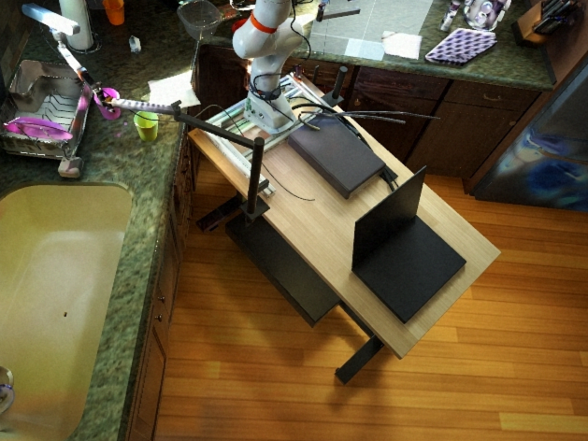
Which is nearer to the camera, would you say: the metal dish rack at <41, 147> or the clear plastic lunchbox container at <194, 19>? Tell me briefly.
The nearer one is the metal dish rack.
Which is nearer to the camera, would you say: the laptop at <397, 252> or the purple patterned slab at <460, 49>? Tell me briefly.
The nearer one is the laptop.
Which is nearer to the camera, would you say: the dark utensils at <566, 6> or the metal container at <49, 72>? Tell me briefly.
The nearer one is the metal container.
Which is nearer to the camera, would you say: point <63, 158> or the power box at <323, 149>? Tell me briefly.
The nearer one is point <63, 158>.
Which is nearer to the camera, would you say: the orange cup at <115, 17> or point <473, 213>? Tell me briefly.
The nearer one is the orange cup at <115, 17>.
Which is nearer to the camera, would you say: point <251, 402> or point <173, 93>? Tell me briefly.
The nearer one is point <173, 93>.
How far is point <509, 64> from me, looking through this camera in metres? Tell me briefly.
It's roughly 2.18 m from the lens.
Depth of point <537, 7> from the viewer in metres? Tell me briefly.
It's 2.11 m away.
